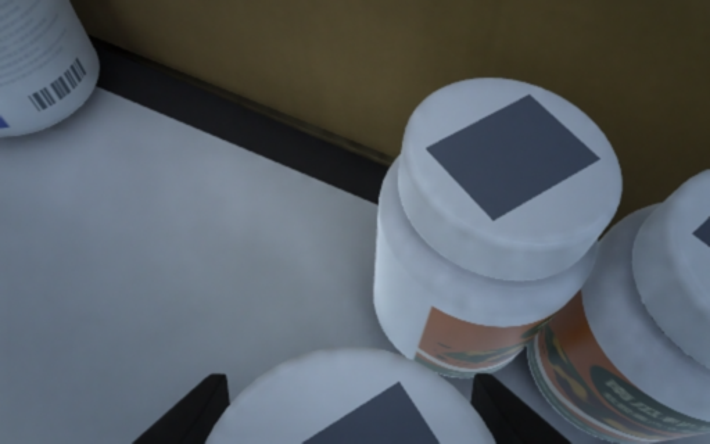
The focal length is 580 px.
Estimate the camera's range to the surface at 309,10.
Looks like 160 millimeters.
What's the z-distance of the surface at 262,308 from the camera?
Estimated at 177 millimeters.
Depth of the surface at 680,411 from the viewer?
Close to 111 millimeters.
